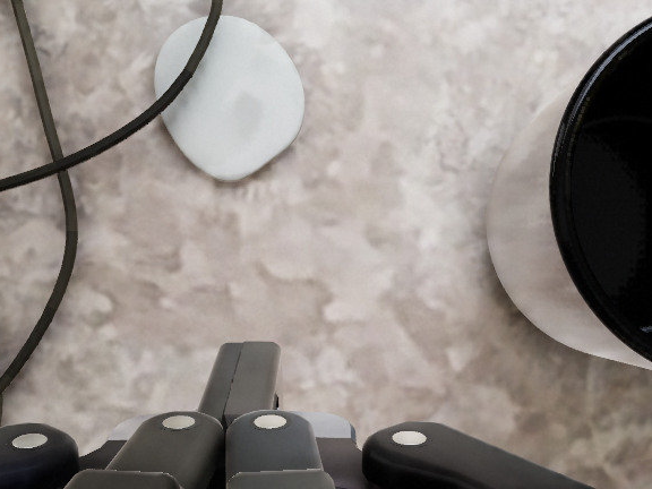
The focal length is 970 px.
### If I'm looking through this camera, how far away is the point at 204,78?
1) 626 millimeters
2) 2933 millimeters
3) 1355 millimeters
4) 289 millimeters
4

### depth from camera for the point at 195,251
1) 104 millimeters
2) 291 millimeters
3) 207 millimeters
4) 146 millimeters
2

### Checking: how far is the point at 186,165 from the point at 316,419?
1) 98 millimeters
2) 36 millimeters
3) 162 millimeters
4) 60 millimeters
3

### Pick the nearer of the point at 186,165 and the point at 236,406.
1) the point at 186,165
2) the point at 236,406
2

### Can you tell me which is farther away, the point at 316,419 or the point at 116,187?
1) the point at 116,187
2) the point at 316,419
1

